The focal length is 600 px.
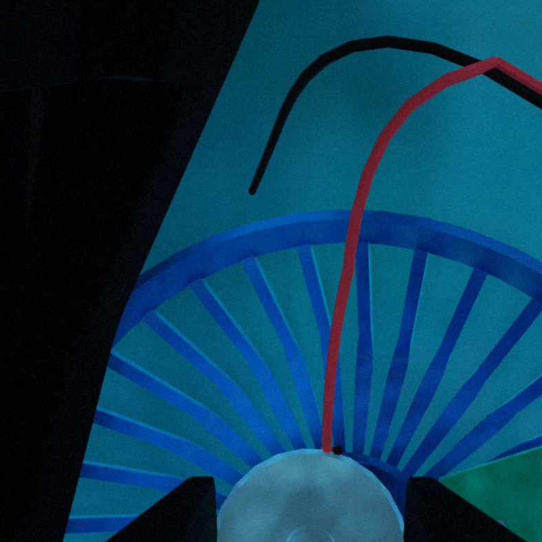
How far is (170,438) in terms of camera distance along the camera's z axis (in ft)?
0.319

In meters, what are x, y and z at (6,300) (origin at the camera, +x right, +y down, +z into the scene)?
(-0.032, 0.004, 0.075)

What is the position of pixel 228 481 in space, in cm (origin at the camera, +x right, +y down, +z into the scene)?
(-0.7, 3.4, 9.7)

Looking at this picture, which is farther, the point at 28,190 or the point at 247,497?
the point at 28,190

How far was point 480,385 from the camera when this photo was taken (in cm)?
9.2

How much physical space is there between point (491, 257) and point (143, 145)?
4.3 centimetres

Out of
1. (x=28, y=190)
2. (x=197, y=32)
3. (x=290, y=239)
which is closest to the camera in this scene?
(x=197, y=32)

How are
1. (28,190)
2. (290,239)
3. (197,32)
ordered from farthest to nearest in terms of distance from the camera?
(28,190) > (290,239) > (197,32)

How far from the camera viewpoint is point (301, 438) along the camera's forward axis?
97 mm

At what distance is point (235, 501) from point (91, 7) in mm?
56

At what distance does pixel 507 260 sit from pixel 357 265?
0.068 ft

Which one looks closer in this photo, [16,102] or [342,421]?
[16,102]

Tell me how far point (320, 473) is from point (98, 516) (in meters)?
0.037

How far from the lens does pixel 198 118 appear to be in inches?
2.63

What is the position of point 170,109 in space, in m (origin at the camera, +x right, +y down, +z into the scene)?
(-0.010, -0.016, 0.061)

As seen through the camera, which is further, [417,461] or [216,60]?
[417,461]

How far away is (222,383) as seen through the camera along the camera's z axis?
99mm

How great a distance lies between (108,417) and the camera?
8.7cm

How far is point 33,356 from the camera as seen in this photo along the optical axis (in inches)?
2.60

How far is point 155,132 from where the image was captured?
6.2 centimetres

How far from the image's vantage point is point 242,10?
6.5 cm

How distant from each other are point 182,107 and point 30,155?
0.767 m

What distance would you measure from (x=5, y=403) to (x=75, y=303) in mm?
14
